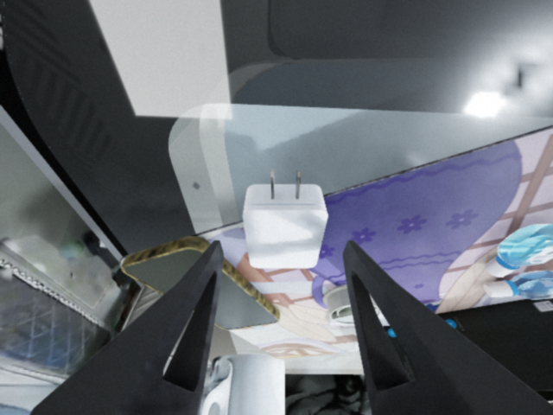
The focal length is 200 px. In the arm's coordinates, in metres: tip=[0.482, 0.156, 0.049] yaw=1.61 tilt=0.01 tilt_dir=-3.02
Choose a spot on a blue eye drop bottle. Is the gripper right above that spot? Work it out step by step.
Blue eye drop bottle: at (518, 252)
Going straight down, the gripper lands at: (283, 240)
Offset right in the picture ≈ 0.162 m
Offset up in the picture ≈ -0.023 m
Picture right, in the arm's axes = (cos(yaw), sin(yaw)) = (cos(1.61), sin(1.61)) = (-0.039, 0.999)
Picture up, in the arm's axes = (-sin(yaw), cos(yaw)) = (-0.999, -0.039)
Move = offset right × picture right + offset up × picture up = 0.162 × (-0.039, 0.999) + (-0.023) × (-0.999, -0.039) = (0.017, 0.163) m
New position = tip + move = (0.482, 0.156) + (0.017, 0.163) = (0.499, 0.319) m
Length of the move = √(0.017² + 0.163²) = 0.164 m
Lined up (within 0.02 m)? 0.164 ≥ 0.02, so no
